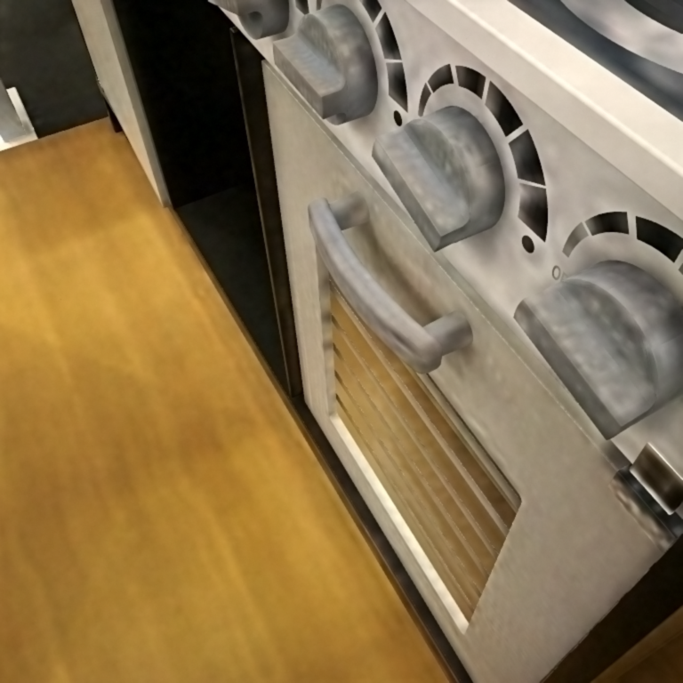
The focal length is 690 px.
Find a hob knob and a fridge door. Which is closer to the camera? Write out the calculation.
Hob knob: pixel (613, 308), depth ~ 15.7 cm
Fridge door: pixel (124, 90), depth ~ 68.4 cm
Compare the depths: 15.7 < 68.4
Closer: hob knob
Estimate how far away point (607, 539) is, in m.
0.230
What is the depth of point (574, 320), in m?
0.168
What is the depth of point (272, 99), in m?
0.360
